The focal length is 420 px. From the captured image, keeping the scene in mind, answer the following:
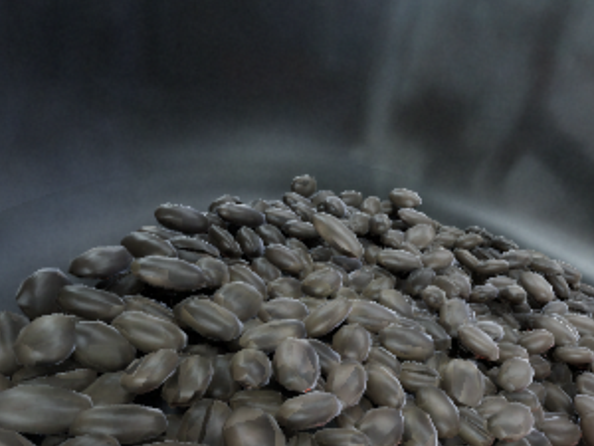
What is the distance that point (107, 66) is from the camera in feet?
0.36

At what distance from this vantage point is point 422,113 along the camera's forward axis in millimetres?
159

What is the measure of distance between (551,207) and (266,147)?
0.375ft

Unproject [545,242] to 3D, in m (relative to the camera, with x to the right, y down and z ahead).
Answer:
(0.105, 0.008, 0.159)

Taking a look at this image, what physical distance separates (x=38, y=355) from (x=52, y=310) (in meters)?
0.01

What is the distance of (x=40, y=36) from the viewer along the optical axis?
9.6 centimetres

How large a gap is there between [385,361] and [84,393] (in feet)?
0.17

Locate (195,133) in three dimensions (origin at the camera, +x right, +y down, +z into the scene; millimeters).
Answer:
(-23, -21, 130)

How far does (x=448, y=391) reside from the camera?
0.251 ft

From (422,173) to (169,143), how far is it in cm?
9.1

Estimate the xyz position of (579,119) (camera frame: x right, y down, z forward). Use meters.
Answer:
(0.108, -0.039, 0.149)

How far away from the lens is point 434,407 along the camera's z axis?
0.238ft

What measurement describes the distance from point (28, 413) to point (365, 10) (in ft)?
0.43

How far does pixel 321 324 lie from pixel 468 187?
11.1 cm

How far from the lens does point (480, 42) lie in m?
0.15

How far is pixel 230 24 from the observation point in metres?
0.12

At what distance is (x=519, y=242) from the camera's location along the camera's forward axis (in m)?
0.16

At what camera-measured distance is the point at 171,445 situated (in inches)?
2.29
